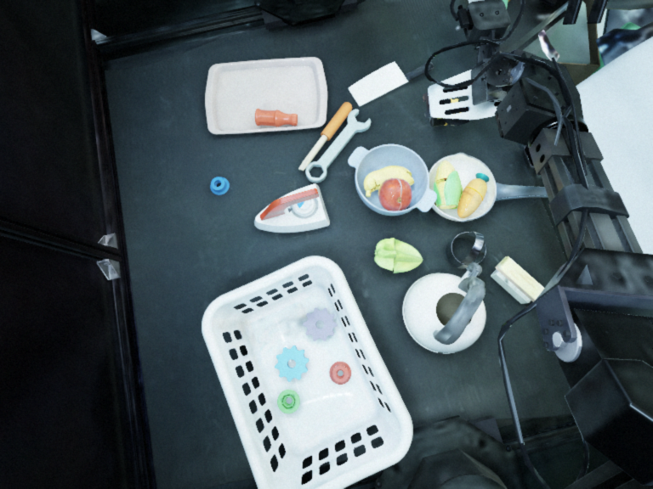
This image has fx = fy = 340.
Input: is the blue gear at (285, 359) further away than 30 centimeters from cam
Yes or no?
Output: yes
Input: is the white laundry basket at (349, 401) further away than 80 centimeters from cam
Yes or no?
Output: no
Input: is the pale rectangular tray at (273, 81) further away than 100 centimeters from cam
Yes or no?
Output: no
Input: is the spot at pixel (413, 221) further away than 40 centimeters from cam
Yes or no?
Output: yes
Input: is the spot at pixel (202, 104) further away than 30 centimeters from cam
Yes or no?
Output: yes
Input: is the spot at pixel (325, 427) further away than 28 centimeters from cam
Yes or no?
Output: yes
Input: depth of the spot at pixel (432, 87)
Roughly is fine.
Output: 48 centimeters from the camera.
